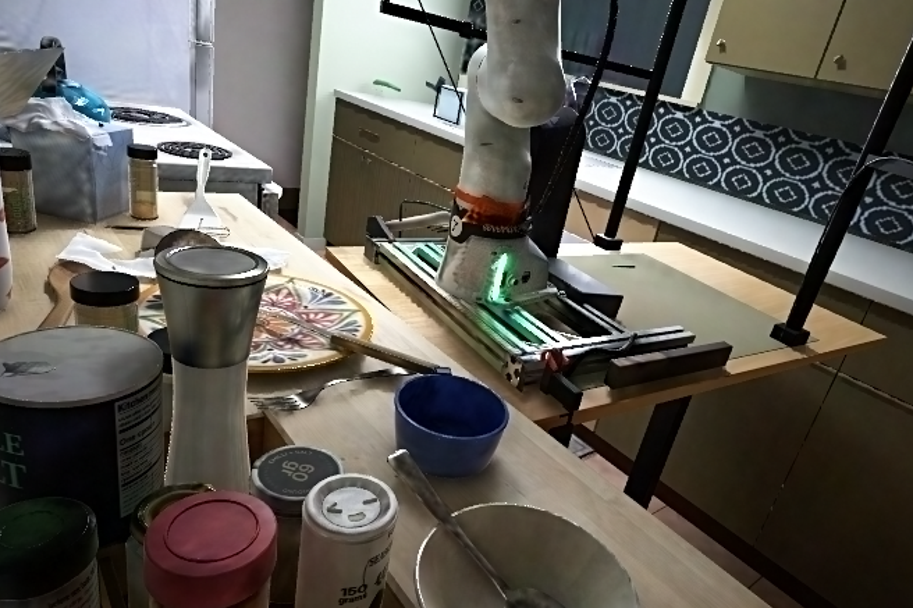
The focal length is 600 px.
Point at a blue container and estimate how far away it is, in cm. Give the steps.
Position in the image: (453, 430)
Endpoints: (394, 399), (495, 449)
Apparent span = √((495 - 394)² + (449 - 399)²) = 113 px
Physical span ≈ 10.2 cm
Depth = focal length × physical span / apparent span = 600 × 10.2 / 113 = 54.2 cm
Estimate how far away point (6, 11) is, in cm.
162.9
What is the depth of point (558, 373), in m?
0.82
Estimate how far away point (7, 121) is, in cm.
83.4
